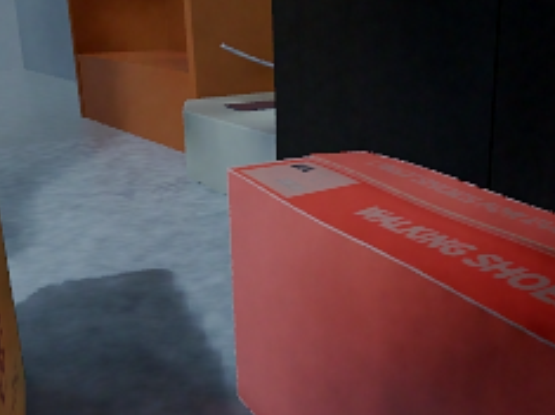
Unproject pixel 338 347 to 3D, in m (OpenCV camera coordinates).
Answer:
(0.032, 0.071, 0.345)

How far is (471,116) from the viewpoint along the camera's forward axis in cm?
57.5

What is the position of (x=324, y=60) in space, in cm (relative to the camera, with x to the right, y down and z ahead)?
(5.2, -16.0, 73.1)

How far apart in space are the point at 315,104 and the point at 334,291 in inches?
17.70

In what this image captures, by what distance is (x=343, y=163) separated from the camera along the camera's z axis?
0.438 meters

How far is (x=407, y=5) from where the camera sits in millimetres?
614

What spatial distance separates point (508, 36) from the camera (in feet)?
1.728

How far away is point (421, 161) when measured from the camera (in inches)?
25.04

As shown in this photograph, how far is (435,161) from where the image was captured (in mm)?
620

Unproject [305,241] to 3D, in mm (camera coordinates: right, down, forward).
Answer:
(16, 18, 359)

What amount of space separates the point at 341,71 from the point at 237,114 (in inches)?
13.39

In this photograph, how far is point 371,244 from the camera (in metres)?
0.305

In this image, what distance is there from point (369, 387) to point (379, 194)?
0.112 metres

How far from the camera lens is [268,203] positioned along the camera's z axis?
0.396 meters

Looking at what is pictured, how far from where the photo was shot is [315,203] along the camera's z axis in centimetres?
37.1
